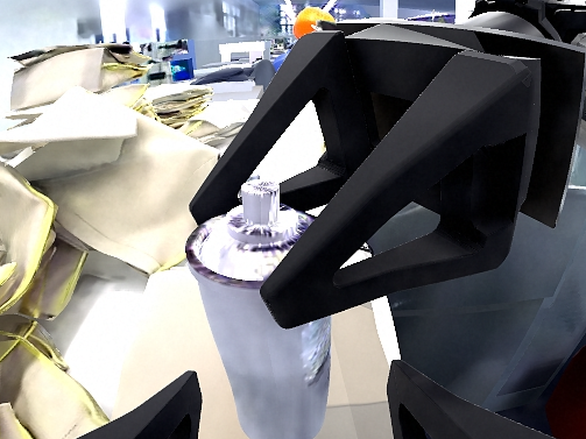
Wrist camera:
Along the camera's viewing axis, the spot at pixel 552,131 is 8.6 cm out.
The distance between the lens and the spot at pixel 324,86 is 11.2 cm.
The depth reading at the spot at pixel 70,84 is 64.3 cm.
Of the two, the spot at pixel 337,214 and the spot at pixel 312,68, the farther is the spot at pixel 312,68.
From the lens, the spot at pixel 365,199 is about 6.9 cm away.
